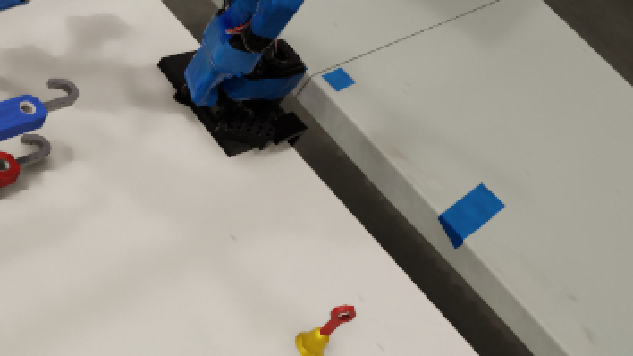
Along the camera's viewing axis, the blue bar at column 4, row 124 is 0.663 m out.
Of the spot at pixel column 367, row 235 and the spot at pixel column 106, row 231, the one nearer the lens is the spot at pixel column 106, row 231.
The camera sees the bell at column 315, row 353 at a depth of 0.791 m.
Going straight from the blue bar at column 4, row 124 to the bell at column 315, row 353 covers 0.316 m.
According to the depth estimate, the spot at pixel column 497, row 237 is 1.048 m from the camera.
